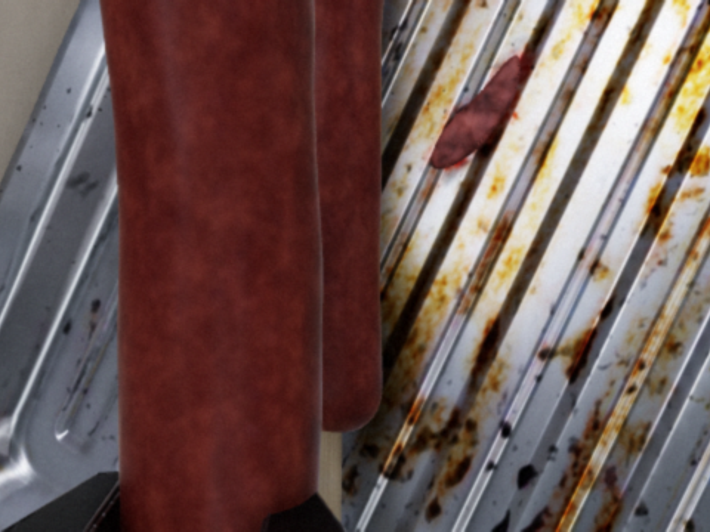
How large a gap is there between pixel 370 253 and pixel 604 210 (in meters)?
0.031

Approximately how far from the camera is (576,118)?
0.151m

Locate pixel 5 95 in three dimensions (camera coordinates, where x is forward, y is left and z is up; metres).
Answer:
(0.184, 0.057, 0.028)

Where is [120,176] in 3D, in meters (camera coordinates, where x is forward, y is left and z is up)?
(0.086, 0.018, 0.007)

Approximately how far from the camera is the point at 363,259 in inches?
5.71

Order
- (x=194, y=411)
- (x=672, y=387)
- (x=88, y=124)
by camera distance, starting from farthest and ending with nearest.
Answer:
(x=88, y=124) > (x=672, y=387) > (x=194, y=411)

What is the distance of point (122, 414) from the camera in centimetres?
8.6

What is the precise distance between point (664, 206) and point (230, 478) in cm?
8.4

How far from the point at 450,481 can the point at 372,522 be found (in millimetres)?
13

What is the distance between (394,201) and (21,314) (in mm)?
60

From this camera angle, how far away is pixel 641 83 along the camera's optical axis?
148 millimetres

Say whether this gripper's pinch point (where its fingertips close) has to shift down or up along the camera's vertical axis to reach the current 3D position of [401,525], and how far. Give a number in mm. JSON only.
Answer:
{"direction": "down", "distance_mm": 18}

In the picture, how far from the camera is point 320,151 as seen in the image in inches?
5.66

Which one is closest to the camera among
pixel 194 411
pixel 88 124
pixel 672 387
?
pixel 194 411

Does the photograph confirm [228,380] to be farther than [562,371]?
No

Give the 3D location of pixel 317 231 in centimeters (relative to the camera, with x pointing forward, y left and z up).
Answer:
(8.8, 0.3, 0.3)

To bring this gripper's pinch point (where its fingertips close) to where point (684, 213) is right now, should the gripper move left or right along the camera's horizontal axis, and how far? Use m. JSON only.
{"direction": "right", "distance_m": 0.053}

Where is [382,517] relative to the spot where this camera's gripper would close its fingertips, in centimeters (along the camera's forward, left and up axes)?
(6.2, -1.5, -1.8)

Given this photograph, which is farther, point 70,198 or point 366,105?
point 70,198

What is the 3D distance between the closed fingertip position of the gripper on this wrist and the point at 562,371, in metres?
0.067

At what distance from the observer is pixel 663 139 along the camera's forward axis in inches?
5.79

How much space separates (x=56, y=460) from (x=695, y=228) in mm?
100

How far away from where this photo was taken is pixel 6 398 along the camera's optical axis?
0.570 ft

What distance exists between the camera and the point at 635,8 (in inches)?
5.90

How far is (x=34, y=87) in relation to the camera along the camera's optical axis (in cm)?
18.2
